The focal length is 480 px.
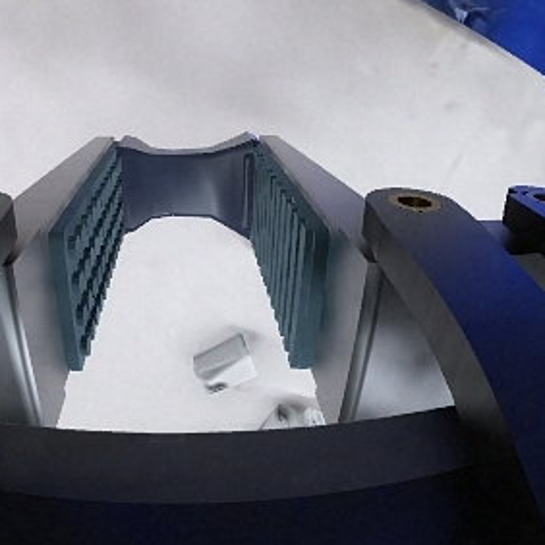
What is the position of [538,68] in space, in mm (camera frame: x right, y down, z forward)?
(213, -144, 310)

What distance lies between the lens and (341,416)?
0.186ft

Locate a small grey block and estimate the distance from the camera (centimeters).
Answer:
(221,372), 17.7 centimeters

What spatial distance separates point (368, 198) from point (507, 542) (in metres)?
0.039

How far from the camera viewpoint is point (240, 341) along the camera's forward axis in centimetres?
18.1

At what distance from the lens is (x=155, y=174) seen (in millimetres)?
105

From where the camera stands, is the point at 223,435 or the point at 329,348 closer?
the point at 223,435

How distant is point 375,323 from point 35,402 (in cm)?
3.9

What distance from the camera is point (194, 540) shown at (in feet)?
0.064

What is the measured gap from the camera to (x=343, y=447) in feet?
0.087

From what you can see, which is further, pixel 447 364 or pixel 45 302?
pixel 45 302

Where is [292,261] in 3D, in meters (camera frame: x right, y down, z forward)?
(0.003, -0.001, 0.068)

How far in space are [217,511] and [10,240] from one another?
0.116 ft

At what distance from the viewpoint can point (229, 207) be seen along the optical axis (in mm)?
109

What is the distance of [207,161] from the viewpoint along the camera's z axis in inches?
4.18

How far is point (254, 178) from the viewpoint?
4.02 inches

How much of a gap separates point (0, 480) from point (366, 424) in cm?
2.1
